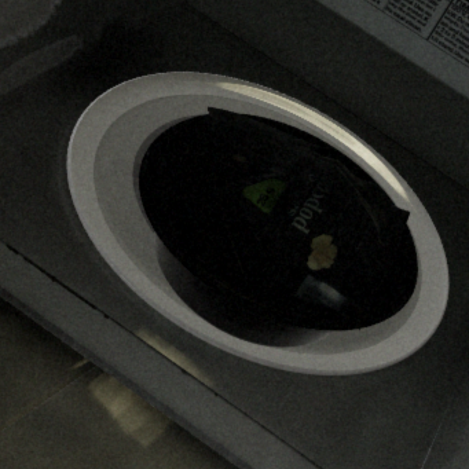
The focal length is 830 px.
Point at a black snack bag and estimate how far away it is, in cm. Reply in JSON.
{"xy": [328, 240], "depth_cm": 45.3}
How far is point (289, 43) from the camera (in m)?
0.694
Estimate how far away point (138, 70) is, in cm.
63.1
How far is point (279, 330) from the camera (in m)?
0.471
